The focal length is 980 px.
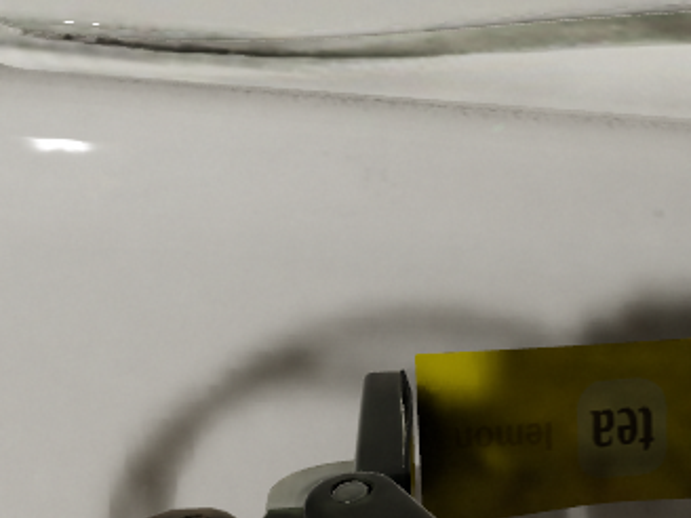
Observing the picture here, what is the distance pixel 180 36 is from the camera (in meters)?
0.20

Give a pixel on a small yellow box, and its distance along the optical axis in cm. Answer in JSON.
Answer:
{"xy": [553, 451], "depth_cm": 16.1}

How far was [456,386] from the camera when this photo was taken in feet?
0.53

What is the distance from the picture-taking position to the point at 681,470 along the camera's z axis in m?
0.16

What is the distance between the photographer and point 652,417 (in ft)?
0.52

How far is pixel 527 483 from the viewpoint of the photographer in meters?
0.16

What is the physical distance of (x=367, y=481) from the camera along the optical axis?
126mm

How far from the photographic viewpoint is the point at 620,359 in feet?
0.53
